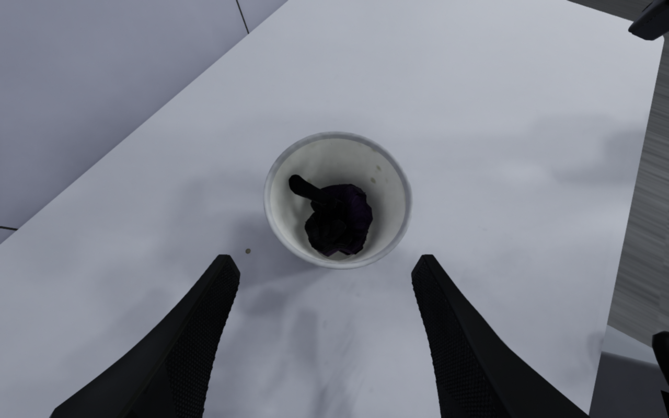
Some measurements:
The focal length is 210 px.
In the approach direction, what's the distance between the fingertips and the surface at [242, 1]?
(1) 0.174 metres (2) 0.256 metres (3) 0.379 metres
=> 3
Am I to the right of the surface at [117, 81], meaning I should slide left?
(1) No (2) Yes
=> 2
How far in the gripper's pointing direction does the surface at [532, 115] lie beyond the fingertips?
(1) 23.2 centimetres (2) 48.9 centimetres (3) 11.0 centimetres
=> 1
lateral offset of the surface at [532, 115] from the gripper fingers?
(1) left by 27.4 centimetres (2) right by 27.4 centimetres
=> 2
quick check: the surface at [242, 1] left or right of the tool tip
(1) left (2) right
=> 1
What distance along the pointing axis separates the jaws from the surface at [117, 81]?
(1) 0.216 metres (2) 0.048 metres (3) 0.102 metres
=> 1
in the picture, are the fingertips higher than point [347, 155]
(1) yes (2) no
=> 2
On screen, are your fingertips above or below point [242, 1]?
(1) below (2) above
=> 1
